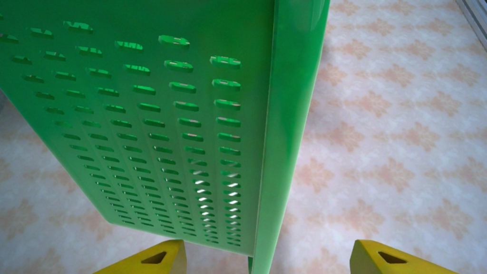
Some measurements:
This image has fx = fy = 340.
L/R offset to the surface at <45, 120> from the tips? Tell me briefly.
3.1 inches left, approximately.

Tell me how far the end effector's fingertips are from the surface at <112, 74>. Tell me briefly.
roughly 2.8 inches

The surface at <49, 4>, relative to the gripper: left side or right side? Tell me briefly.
Left, as far as I can tell.

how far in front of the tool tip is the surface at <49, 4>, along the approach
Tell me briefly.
Looks like 0.3 inches.

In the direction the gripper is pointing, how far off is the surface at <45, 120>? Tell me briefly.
1.2 inches or so.

